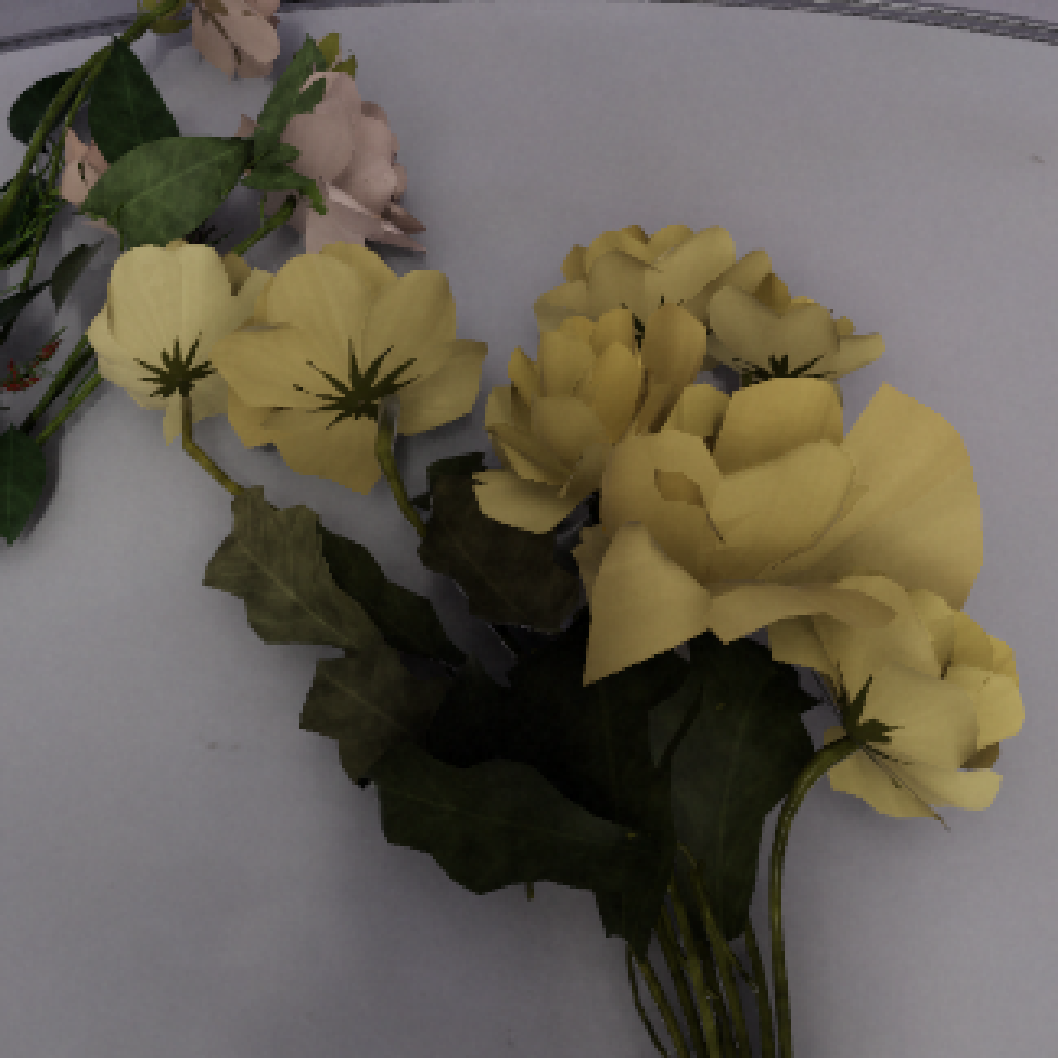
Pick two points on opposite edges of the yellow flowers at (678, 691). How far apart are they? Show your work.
Physical span ≈ 12.6 cm
Edges: (420, 852), (979, 506)
Span in the image = √((979 - 420)² + (852 - 506)²) = 657 px
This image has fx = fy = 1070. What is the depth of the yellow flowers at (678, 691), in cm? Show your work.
Distance from the camera = focal length · physical span / span in the image = 1070 · 12.6 / 657 = 20.5 cm
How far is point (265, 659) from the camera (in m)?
0.247
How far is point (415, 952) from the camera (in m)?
0.214
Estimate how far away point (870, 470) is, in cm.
18.7
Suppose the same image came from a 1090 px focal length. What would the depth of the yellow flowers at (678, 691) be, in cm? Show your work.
Distance from the camera = focal length · physical span / span in the image = 1090 · 12.6 / 657 = 20.9 cm
